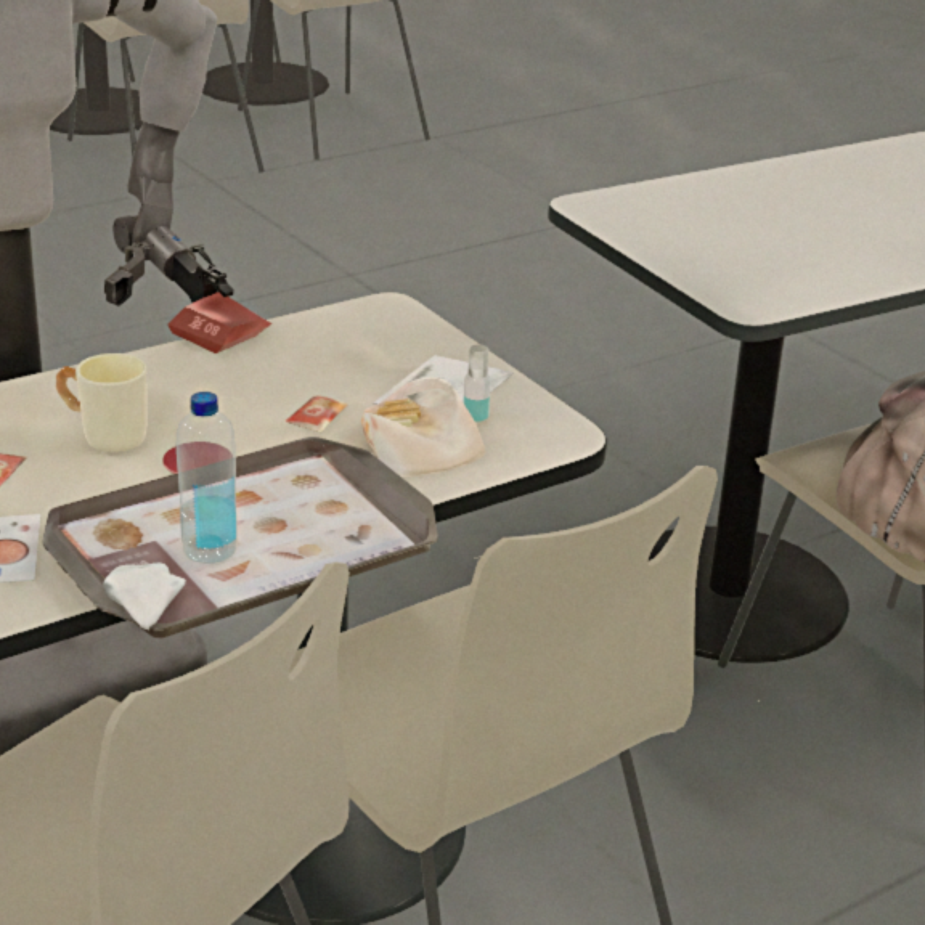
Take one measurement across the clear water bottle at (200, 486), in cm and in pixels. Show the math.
True size ≈ 6.3 cm
Opposite edges: (179, 487), (235, 486)
Apparent size = √((235 - 179)² + (487 - 486)²) = 56 px
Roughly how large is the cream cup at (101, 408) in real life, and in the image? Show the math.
True size ≈ 12.7 cm
Opposite edges: (101, 355), (101, 451)
Apparent size = 451 - 355 = 96 px
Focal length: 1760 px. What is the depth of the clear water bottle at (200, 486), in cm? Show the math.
Distance = focal length · true size / apparent size = 1760 · 6.3 / 56 = 198.0 cm
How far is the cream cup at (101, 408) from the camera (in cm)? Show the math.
Distance = focal length · true size / apparent size = 1760 · 12.7 / 96 = 232.8 cm
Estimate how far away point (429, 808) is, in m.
2.173
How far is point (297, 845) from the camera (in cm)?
200.1
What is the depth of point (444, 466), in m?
2.261
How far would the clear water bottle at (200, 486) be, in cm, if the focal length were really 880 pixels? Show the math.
Distance = focal length · true size / apparent size = 880 · 6.3 / 56 = 99.0 cm
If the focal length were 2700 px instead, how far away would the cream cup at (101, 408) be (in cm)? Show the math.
Distance = focal length · true size / apparent size = 2700 · 12.7 / 96 = 357.2 cm
